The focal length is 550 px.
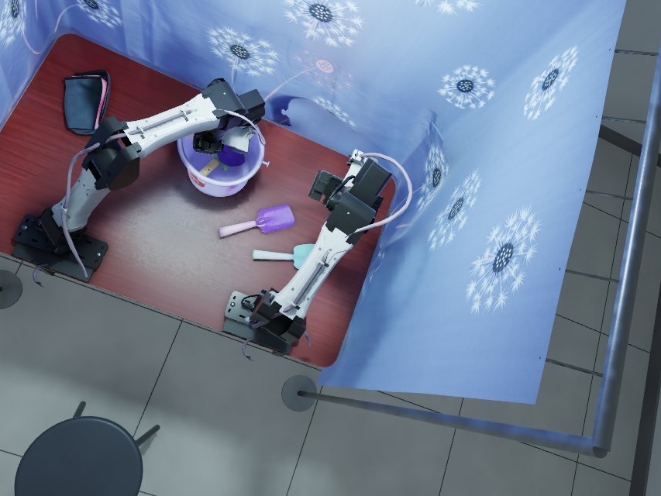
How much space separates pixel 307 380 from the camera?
7.059ft

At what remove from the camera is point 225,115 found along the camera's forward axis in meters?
1.096

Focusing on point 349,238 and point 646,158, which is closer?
point 646,158

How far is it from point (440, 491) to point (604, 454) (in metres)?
1.801

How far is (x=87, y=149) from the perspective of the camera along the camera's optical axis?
1048 millimetres

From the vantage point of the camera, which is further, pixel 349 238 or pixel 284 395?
pixel 284 395

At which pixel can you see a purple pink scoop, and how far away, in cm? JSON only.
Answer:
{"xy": [275, 222], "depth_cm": 148.4}

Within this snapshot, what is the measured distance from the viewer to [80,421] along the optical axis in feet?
5.021

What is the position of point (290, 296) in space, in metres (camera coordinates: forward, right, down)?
(0.964, -0.069, 0.085)

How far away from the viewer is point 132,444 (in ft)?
5.086

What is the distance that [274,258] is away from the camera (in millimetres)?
1459

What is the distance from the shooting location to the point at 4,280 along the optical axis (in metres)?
1.965

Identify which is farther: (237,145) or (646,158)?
(237,145)

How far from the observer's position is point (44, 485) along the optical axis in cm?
147.7

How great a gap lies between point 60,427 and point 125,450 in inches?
7.33

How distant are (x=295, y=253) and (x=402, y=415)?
1.840 feet

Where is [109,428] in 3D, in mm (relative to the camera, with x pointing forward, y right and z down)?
(1544, -616, 503)
